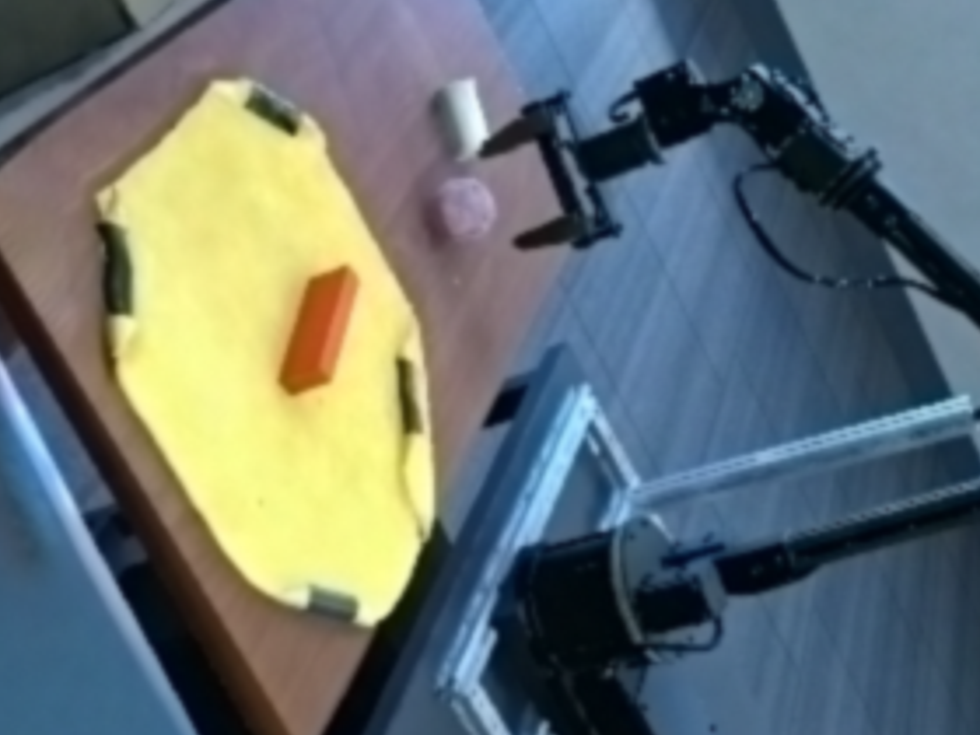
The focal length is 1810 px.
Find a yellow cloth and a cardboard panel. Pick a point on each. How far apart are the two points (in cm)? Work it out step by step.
Yellow cloth: at (225, 288), depth: about 97.2 cm
Cardboard panel: at (12, 124), depth: about 89.8 cm
Gap in the image plane: about 13.1 cm
Depth gap = 97.2 - 89.8 = 7.4 cm
Straight-line distance = sqrt(gap in the image plane^2 + depth gap^2) = sqrt(13.1^2 + 7.4^2) = 15.0 cm
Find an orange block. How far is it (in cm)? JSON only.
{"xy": [316, 309], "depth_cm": 101.5}
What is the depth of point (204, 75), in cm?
102.2
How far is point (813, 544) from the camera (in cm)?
112.4
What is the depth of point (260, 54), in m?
1.083
